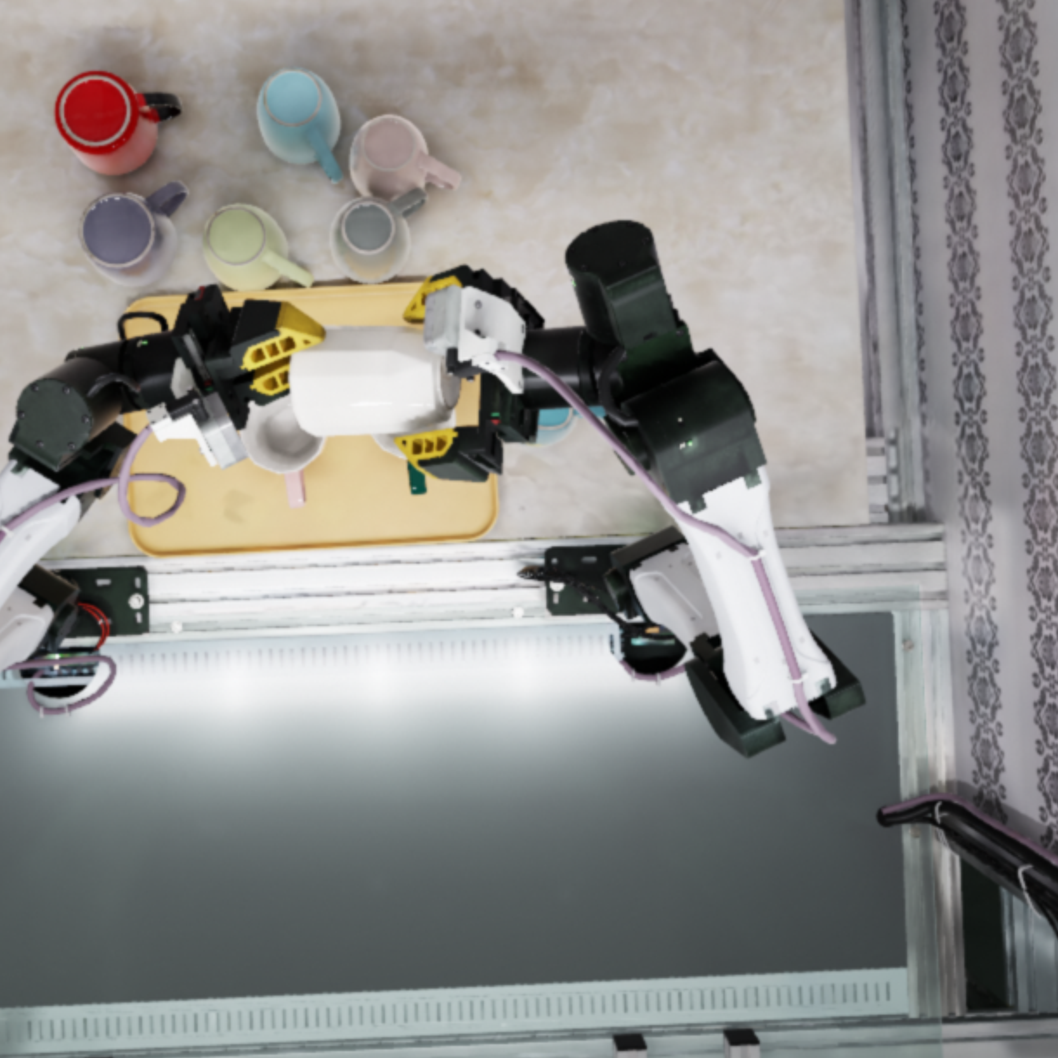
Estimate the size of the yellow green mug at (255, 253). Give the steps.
True size ≈ 7.9 cm
Endpoints: (219, 279), (284, 234)
Size in the image = √((284 - 219)² + (279 - 234)²) = 79 px
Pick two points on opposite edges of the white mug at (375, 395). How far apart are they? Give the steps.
True size ≈ 7.9 cm
Endpoints: (373, 326), (377, 433)
Size in the image = √((377 - 373)² + (433 - 326)²) = 107 px
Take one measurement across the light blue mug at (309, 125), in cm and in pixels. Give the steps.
True size ≈ 8.1 cm
Endpoints: (260, 128), (339, 124)
Size in the image = √((339 - 260)² + (128 - 124)²) = 79 px
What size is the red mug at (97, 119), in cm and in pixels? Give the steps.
True size ≈ 10.7 cm
Endpoints: (55, 106), (155, 139)
Size in the image = √((155 - 55)² + (139 - 106)²) = 105 px
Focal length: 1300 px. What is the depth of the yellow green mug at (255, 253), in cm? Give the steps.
Distance from the camera = focal length · true size / size in the image = 1300 · 7.9 / 79 = 130.0 cm
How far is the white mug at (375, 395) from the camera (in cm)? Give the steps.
Distance from the camera = focal length · true size / size in the image = 1300 · 7.9 / 107 = 96.0 cm
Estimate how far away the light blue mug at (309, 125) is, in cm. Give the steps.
Distance from the camera = focal length · true size / size in the image = 1300 · 8.1 / 79 = 133.3 cm
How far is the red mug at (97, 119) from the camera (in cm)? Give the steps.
Distance from the camera = focal length · true size / size in the image = 1300 · 10.7 / 105 = 132.5 cm
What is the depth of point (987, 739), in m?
1.262
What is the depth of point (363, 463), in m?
1.332
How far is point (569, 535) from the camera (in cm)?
133.5
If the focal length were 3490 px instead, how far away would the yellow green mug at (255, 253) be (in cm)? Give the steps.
Distance from the camera = focal length · true size / size in the image = 3490 · 7.9 / 79 = 349.0 cm
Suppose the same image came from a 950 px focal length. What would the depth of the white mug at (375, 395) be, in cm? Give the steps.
Distance from the camera = focal length · true size / size in the image = 950 · 7.9 / 107 = 70.1 cm
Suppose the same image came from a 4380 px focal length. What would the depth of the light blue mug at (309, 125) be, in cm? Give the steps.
Distance from the camera = focal length · true size / size in the image = 4380 · 8.1 / 79 = 449.1 cm
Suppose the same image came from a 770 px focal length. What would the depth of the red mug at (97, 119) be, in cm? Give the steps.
Distance from the camera = focal length · true size / size in the image = 770 · 10.7 / 105 = 78.5 cm
